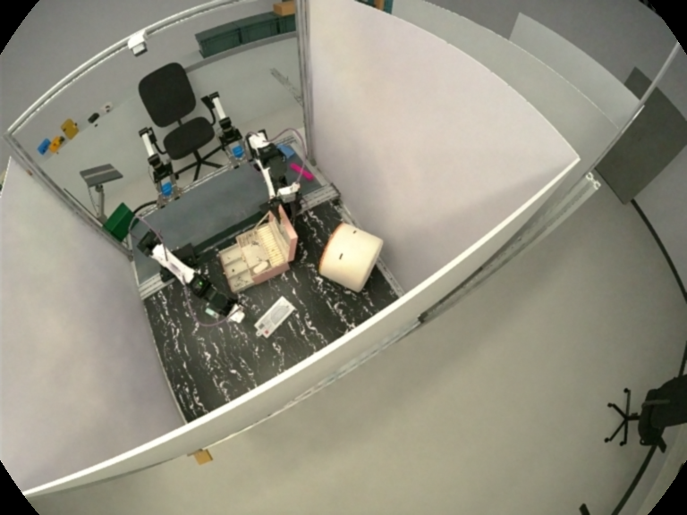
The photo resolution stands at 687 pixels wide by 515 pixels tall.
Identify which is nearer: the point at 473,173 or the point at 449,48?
the point at 449,48

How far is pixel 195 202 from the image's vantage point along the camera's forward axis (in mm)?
1377

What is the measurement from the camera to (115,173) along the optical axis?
3.636 feet

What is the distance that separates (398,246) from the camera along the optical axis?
1.100 meters

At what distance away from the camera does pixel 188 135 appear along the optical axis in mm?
2036

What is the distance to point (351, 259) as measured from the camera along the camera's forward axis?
996mm

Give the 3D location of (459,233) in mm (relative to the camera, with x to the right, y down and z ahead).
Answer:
(325, -67, 723)

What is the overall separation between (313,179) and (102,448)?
150.0 cm

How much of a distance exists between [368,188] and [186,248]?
37.09 inches

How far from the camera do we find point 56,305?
479 millimetres

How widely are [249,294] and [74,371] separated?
801 millimetres

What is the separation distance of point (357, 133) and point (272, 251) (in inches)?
24.18

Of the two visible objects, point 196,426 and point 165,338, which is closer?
point 196,426

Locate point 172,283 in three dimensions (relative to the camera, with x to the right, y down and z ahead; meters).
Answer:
(-0.844, 0.130, 1.169)

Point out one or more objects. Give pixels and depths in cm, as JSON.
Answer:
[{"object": "cream cylinder", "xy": [344, 247], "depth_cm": 100.5}, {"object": "pink jewelry box", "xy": [284, 249], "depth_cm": 117.7}]

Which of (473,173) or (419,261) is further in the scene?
(419,261)

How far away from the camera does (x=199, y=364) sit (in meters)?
1.020

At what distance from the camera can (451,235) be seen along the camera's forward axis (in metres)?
0.762
